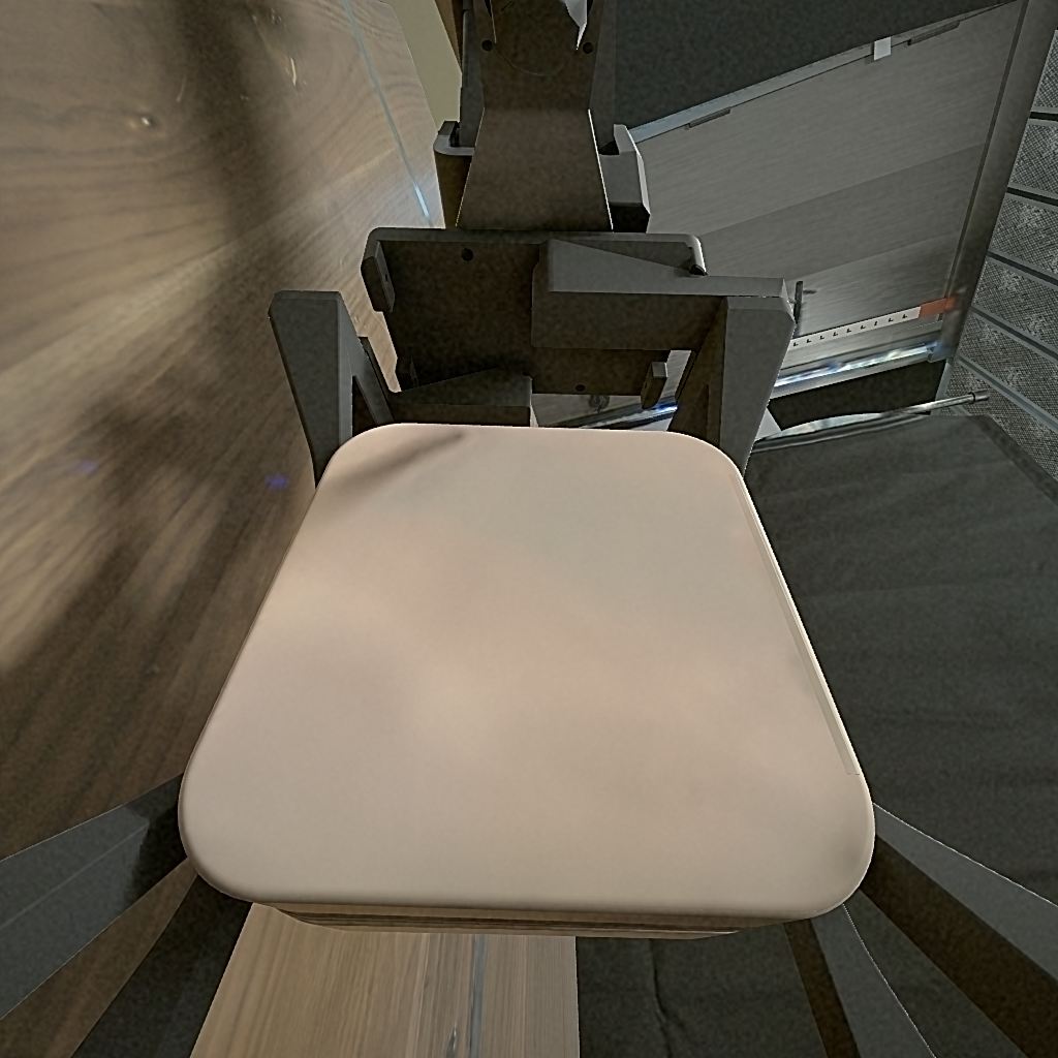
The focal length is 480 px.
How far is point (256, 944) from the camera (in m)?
0.162
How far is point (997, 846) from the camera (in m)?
0.564
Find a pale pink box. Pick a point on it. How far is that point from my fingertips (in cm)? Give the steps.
Where the fingertips would meet: pixel (521, 749), depth: about 10.4 cm
Pale pink box: pixel (554, 743), depth: about 7.0 cm
Forward = object depth - fingertip depth = 7.0 - 10.4 = -3.4 cm
Right of the fingertips: about 0.5 cm
Down from the fingertips: about -1.7 cm
Straight-line distance = sqrt(forward^2 + right^2 + down^2) = sqrt((-3.4)^2 + 0.5^2 + (-1.7)^2) = 3.8 cm
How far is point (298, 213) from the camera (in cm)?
27.6
